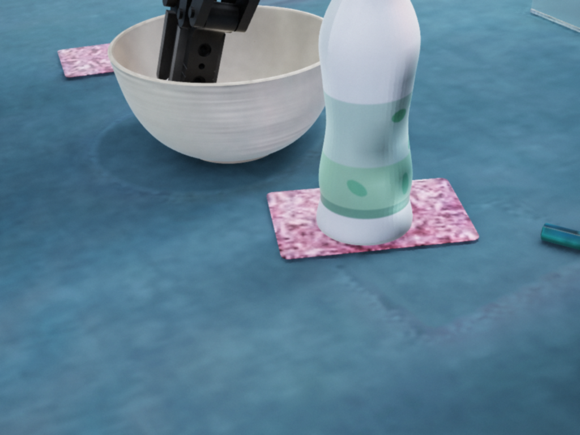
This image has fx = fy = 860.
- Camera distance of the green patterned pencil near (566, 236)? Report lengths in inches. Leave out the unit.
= 13.8
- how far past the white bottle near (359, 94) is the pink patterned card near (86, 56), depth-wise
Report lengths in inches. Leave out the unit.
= 9.6
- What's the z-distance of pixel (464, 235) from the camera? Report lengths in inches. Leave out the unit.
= 14.2
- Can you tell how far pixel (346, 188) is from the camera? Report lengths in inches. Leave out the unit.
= 13.6
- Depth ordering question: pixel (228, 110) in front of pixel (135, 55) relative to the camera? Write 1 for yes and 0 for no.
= 1
